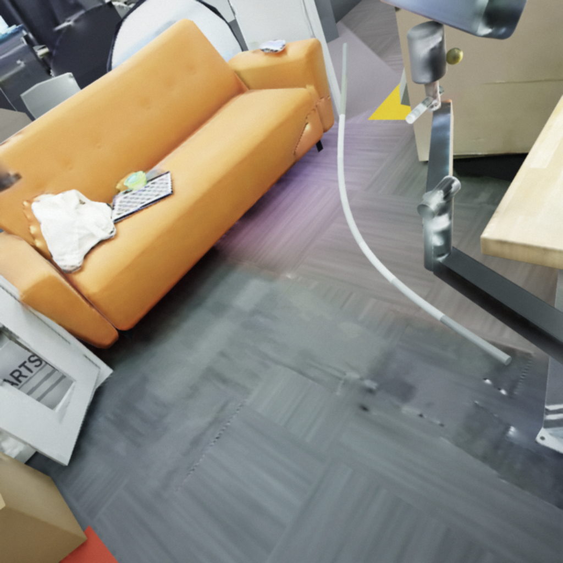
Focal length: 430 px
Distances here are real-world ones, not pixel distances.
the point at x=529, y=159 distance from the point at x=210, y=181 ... 4.9 feet
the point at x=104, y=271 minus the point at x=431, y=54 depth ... 4.8 feet
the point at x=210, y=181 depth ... 6.7 feet
